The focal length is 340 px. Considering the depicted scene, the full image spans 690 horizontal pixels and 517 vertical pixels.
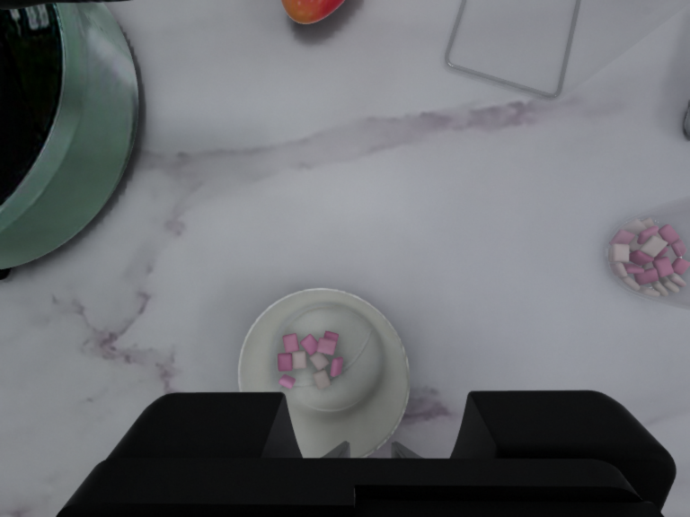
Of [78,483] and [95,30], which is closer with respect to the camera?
[95,30]

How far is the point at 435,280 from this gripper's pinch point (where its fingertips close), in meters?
0.163

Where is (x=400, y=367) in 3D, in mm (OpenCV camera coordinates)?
(40, 79, 242)

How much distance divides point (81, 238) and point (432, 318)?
0.308 m

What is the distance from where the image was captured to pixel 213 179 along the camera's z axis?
0.942 feet

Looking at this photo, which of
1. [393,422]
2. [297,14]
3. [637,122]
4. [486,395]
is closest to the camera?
[486,395]

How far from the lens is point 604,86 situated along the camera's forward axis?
280mm

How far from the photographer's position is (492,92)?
11.12 inches

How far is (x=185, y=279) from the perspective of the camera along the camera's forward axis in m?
0.285

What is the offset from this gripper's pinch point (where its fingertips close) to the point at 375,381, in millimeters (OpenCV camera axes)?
(14, 18, 131)

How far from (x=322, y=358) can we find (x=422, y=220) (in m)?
0.141

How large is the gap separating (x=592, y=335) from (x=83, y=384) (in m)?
0.428

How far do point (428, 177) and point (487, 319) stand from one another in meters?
0.128

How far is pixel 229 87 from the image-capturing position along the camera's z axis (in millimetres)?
289

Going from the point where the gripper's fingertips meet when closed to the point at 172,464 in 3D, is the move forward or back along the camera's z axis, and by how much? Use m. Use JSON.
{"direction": "back", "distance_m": 0.107}

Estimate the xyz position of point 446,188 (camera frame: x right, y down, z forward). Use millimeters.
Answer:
(86, -59, 281)

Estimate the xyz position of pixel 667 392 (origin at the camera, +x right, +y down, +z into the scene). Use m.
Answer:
(0.261, 0.109, 0.271)

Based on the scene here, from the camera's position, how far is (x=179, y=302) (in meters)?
0.285

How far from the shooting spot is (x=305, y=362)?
273 mm

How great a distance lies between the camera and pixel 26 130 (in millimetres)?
224

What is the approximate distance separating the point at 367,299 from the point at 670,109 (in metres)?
0.297

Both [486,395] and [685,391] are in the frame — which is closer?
[486,395]

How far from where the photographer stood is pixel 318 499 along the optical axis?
3.3 cm

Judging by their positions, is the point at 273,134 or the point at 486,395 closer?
the point at 486,395

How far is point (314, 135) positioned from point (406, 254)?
0.127 meters

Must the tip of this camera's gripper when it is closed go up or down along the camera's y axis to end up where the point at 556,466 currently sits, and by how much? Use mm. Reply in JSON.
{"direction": "up", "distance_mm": 61}

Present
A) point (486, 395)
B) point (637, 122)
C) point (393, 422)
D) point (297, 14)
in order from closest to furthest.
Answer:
point (486, 395)
point (393, 422)
point (297, 14)
point (637, 122)
